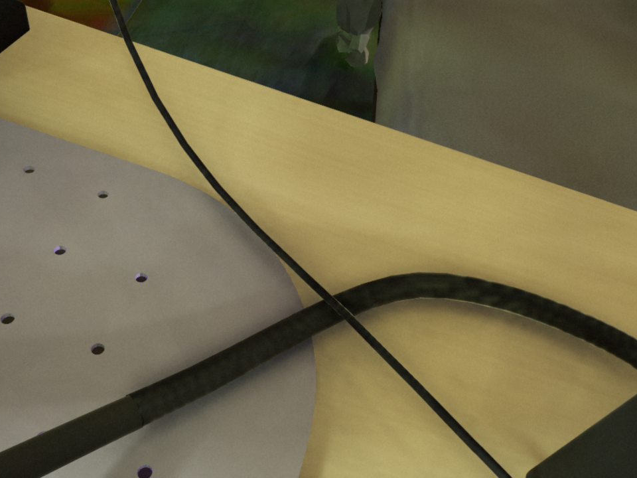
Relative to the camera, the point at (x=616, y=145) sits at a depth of 40.8 inches.
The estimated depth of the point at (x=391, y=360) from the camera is 9.3 inches.
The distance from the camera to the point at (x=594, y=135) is 40.9 inches.
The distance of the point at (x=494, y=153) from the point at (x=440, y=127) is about 3.8 inches.
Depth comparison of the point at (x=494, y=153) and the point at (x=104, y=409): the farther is the point at (x=494, y=153).
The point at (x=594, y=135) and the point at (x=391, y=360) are 37.9 inches apart.
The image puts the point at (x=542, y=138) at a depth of 39.6 inches.
